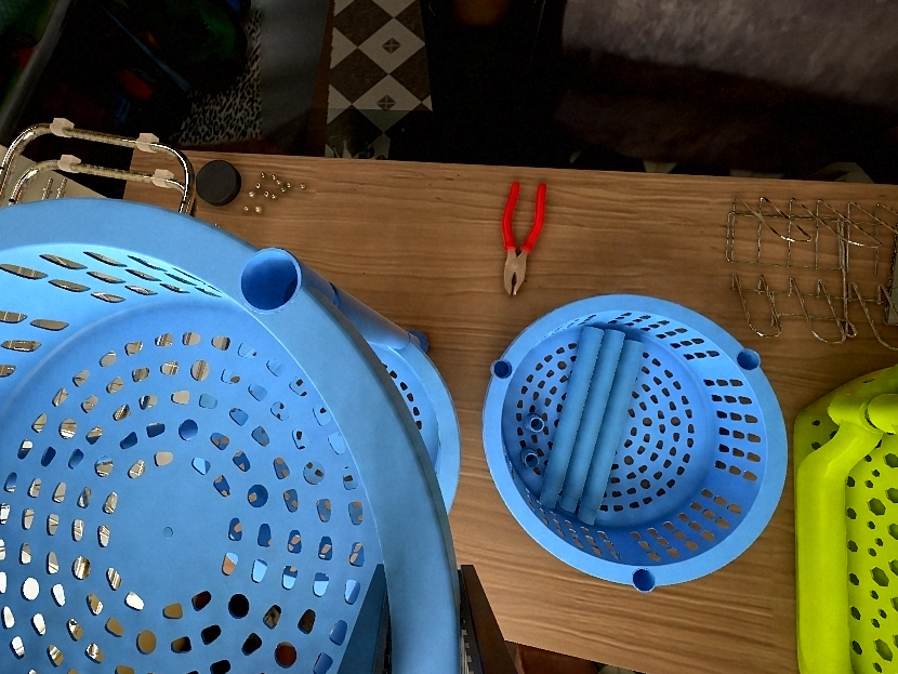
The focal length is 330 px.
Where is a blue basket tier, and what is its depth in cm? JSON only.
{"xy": [502, 449], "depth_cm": 35.0}
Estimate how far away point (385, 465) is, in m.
0.10
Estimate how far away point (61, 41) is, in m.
1.11
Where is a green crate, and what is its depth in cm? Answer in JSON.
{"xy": [819, 663], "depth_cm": 30.4}
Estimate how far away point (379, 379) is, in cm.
10.1
